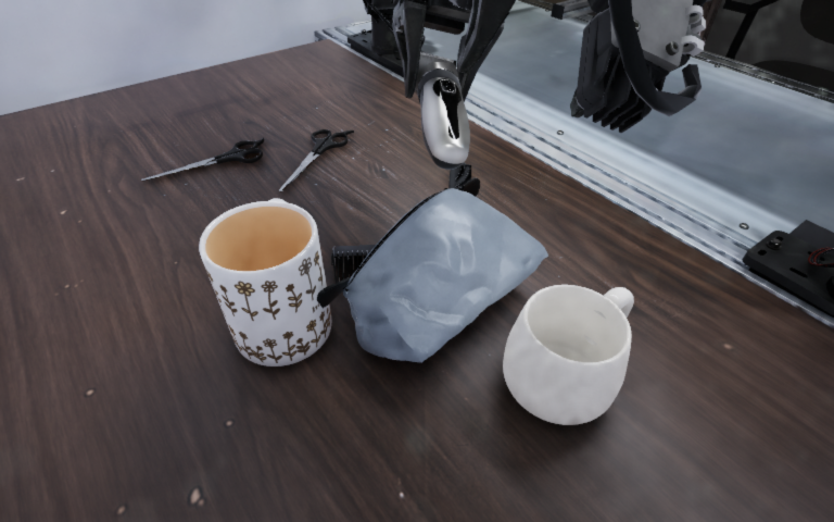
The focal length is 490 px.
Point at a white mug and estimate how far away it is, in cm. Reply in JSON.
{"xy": [578, 373], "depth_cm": 33.1}
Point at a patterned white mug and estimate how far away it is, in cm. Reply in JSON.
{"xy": [265, 305], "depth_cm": 36.0}
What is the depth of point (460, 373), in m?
0.41
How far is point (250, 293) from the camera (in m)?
0.35
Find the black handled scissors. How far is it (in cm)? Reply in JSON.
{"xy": [235, 157], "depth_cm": 65.0}
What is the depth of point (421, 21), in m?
0.43
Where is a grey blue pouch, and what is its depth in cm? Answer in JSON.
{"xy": [458, 246], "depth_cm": 41.6}
